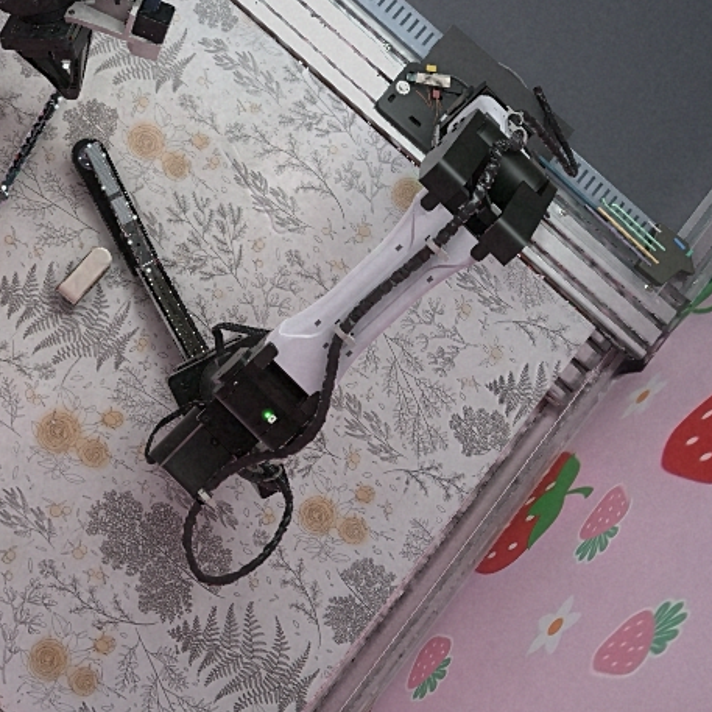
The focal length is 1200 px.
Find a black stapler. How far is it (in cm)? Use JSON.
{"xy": [140, 243], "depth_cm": 123.0}
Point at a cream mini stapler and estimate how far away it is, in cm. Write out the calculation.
Position in the image: (80, 281)
Opposite edges: (65, 297), (107, 251)
Apparent size = √((107 − 65)² + (297 − 251)²) = 62 px
Physical size ≈ 6.3 cm
Depth = focal length × physical size ÷ apparent size = 1200 × 6.3 ÷ 62 = 121.9 cm
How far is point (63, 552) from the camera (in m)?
1.201
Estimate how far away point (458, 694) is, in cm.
112.4
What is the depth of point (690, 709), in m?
0.822
